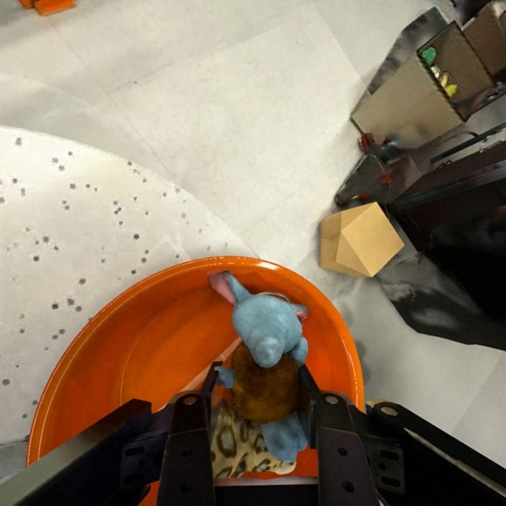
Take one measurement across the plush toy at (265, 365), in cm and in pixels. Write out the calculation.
True size ≈ 4.9 cm
Endpoints: (214, 369), (303, 363)
Apparent size = sqrt((303 - 214)^2 + (369 - 363)^2) = 89 px
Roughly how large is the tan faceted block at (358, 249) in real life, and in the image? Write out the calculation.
True size ≈ 23.5 cm
Endpoints: (335, 214), (374, 274)
Apparent size = sqrt((374 - 335)^2 + (274 - 214)^2) = 72 px
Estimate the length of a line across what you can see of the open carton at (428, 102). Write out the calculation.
True size ≈ 26.8 cm
Endpoints: (399, 67), (450, 130)
Apparent size = sqrt((450 - 399)^2 + (130 - 67)^2) = 81 px
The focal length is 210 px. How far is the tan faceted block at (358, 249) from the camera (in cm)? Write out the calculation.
Distance from the camera = focal length * true size / apparent size = 210 * 23.5 / 72 = 68.5 cm
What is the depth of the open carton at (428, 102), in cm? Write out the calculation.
Distance from the camera = focal length * true size / apparent size = 210 * 26.8 / 81 = 69.5 cm
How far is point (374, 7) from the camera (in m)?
1.007
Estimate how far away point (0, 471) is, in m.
0.111
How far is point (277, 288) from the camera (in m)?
0.143
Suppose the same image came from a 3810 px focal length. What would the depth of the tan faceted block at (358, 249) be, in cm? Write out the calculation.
Distance from the camera = focal length * true size / apparent size = 3810 * 23.5 / 72 = 1243.5 cm
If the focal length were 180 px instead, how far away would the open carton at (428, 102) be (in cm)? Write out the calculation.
Distance from the camera = focal length * true size / apparent size = 180 * 26.8 / 81 = 59.6 cm
